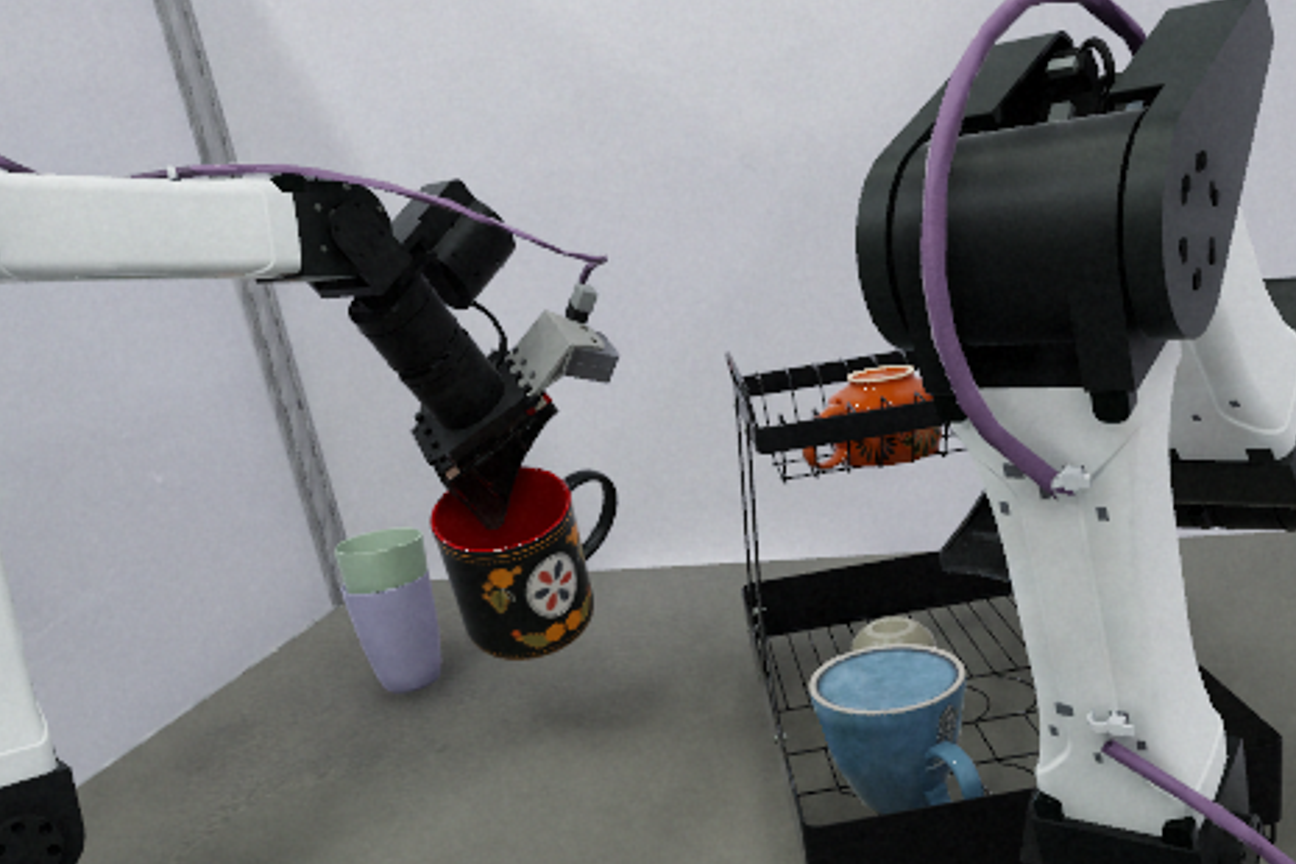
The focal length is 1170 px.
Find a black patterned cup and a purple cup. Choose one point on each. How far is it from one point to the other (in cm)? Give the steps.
Black patterned cup: at (522, 586), depth ≈ 85.3 cm
Purple cup: at (411, 650), depth ≈ 106.9 cm
Difference in the image plane ≈ 15.3 cm
Depth difference = 106.9 - 85.3 = 21.6 cm
Distance = √(difference in the image plane² + depth difference²) = √(15.3² + 21.6²) = 26.5 cm
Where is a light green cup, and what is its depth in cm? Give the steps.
Pixel: (391, 558)
Edge pixels: (340, 570), (426, 549)
Size in the image = √((426 - 340)² + (570 - 549)²) = 89 px
Physical size ≈ 7.6 cm
Depth = focal length · physical size / size in the image = 1170 · 7.6 / 89 = 99.9 cm
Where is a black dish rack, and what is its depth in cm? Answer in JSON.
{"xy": [907, 854], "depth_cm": 64.3}
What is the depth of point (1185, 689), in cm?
43.2
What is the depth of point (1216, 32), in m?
0.33
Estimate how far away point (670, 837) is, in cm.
78.9
